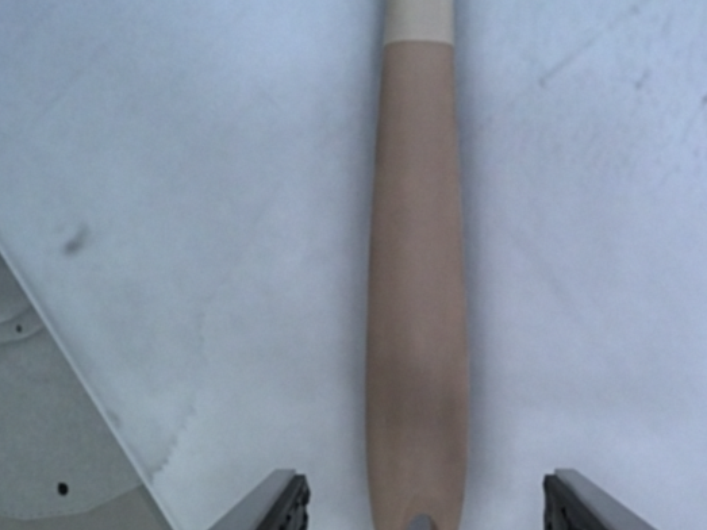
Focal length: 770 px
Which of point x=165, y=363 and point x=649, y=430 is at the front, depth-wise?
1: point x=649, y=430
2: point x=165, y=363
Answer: 1
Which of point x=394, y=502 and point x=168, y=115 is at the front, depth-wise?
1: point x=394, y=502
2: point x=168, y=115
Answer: 1
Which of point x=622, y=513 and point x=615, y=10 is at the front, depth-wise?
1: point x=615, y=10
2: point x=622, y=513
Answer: 2
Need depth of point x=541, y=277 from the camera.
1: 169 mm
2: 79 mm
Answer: 1
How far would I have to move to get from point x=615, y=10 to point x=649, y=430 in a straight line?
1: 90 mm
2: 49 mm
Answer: 1
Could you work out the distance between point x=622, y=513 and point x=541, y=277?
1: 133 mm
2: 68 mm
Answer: 2
